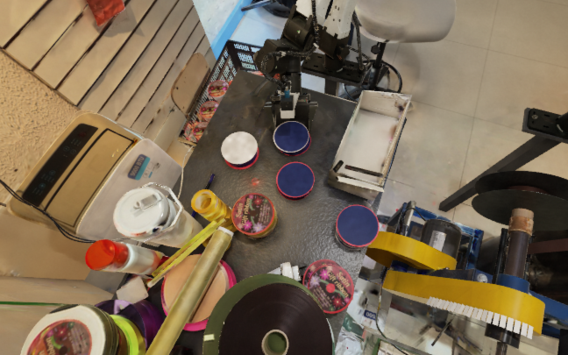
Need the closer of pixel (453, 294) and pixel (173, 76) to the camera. pixel (453, 294)
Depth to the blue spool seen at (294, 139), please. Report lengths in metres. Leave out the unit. 0.778
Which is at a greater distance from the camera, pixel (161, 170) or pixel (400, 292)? pixel (161, 170)
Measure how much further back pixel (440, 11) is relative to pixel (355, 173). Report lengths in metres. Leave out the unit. 0.420
